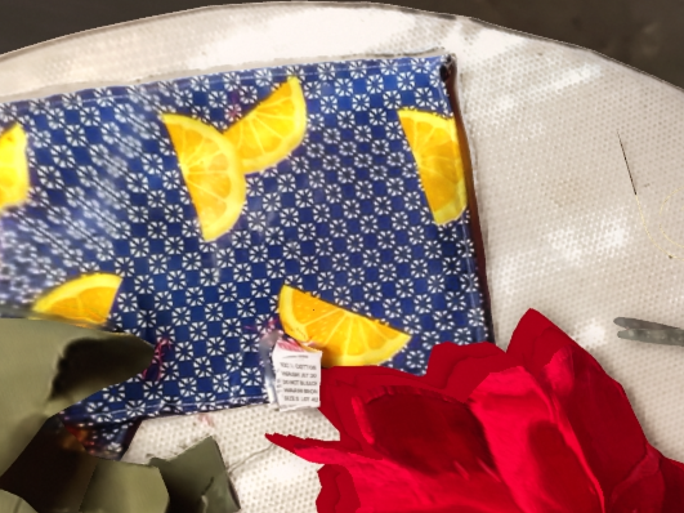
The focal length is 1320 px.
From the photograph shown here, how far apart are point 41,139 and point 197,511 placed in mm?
227

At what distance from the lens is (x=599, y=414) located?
0.751m

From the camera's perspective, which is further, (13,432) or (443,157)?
(443,157)

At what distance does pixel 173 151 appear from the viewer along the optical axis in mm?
750

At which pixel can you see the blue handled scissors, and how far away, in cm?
(657, 331), 76.3 cm

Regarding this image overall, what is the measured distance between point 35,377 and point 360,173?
0.708 ft

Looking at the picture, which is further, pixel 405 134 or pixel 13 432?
pixel 405 134

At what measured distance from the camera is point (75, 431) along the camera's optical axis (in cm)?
72.2

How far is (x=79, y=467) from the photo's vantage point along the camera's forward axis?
28.16 inches

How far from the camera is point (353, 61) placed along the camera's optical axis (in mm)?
779

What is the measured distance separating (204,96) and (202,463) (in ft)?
0.691

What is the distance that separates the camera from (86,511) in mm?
704

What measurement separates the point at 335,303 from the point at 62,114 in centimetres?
19.0

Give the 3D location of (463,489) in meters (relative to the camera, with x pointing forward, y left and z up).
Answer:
(0.731, -0.067, -0.129)

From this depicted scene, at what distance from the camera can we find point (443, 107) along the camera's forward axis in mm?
778

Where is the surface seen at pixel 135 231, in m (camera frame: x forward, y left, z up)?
(0.732, 0.114, 0.014)

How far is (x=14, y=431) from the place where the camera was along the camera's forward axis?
68.8 cm
